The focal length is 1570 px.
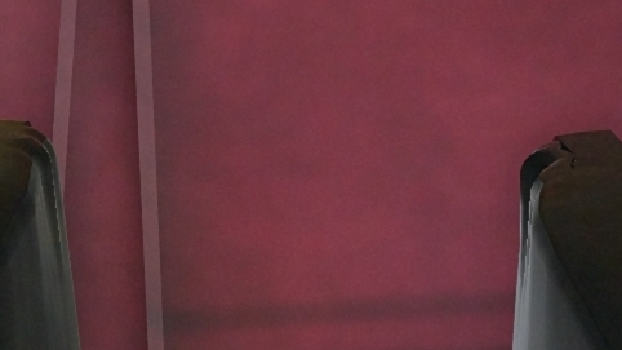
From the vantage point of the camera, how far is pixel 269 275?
4.77 inches

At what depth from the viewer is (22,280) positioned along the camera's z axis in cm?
8.2

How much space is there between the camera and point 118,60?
0.120 m

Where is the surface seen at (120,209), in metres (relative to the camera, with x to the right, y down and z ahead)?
(-0.015, 0.003, 0.123)

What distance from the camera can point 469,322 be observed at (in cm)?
12.4

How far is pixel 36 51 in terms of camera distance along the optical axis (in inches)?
6.05

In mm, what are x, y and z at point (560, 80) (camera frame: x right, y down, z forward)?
(19, -7, 119)

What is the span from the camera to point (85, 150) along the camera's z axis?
12.2cm

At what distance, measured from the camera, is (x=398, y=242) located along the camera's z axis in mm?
122

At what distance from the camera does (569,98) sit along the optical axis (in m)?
0.120

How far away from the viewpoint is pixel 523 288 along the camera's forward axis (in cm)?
9.0

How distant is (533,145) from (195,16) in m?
0.028

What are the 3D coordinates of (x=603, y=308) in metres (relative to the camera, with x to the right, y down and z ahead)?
(0.013, 0.006, 0.070)
